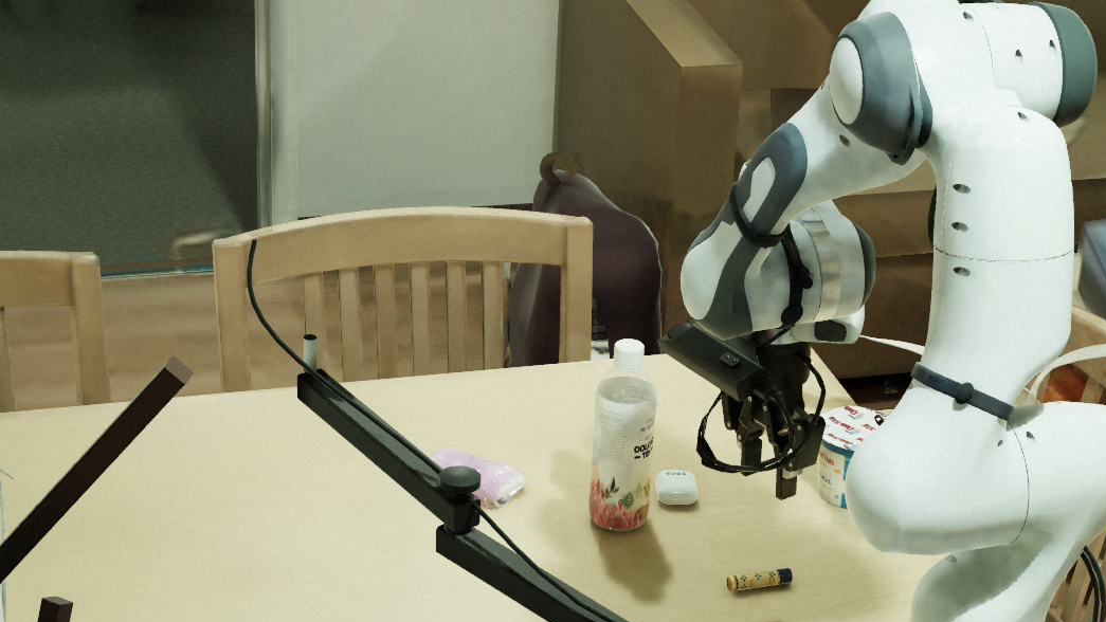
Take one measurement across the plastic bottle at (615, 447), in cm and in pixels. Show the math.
True span ≈ 6.4 cm
Opposite edges: (592, 446), (652, 450)
Span in the image = √((652 - 592)² + (450 - 446)²) = 60 px
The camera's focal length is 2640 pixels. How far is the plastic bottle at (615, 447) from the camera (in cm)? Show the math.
Depth = focal length × true span / span in the image = 2640 × 6.4 / 60 = 281.6 cm
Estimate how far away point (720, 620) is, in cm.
269.1
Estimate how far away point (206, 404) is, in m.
3.013
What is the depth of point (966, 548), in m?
2.124
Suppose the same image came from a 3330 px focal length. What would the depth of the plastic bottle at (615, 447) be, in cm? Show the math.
Depth = focal length × true span / span in the image = 3330 × 6.4 / 60 = 355.2 cm
